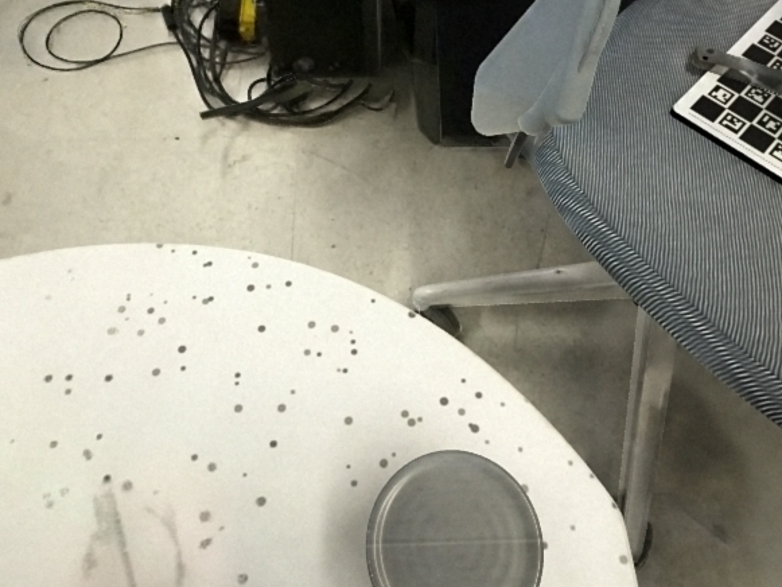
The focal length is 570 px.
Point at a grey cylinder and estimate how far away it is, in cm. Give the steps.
Location: (477, 584)
Edge pixels: (366, 551), (543, 551)
Size in pixels = 543 - 366 = 177 px
Actual size ≈ 4.2 cm
Distance = focal length · actual size / size in pixels = 570 · 4.2 / 177 = 13.5 cm
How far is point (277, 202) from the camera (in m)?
0.945
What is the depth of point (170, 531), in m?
0.196
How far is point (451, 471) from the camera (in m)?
0.146
